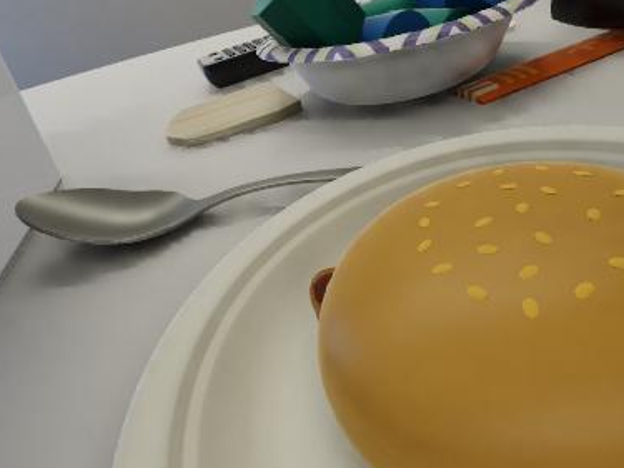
From the camera's viewpoint, the closer of the silver spoon near <89, 209> and the spot at <598, 204> is the spot at <598, 204>.
Of the spot at <137, 159> and the green octagonal block near <300, 19>, the one with the larger depth is the spot at <137, 159>.
The depth of the patterned bowl near <330, 79> is 211 mm.
The spot at <465, 190> is at a depth of 74 mm.
Taking depth into account, the patterned bowl near <330, 79> and the green octagonal block near <300, 19> are 28 mm apart.
The camera sees the spot at <67, 272> at a depth of 166 mm.
The actual distance between the spot at <598, 204> and the silver spoon near <89, 209> is close to 175 mm.
